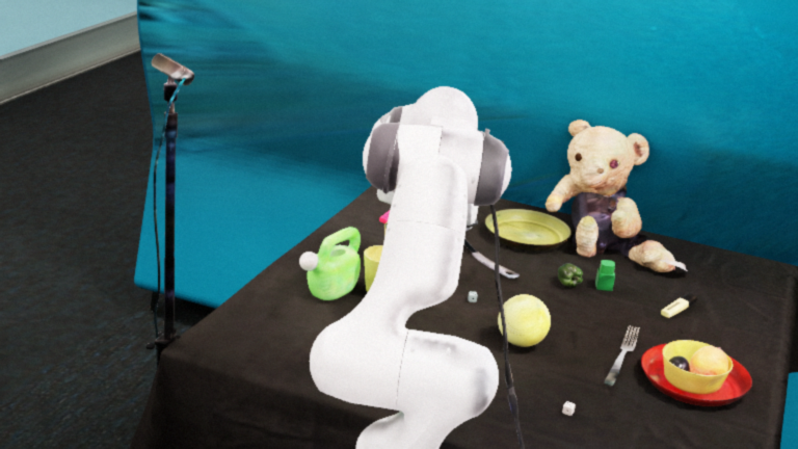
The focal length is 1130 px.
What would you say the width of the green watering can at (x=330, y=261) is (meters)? about 0.1 m
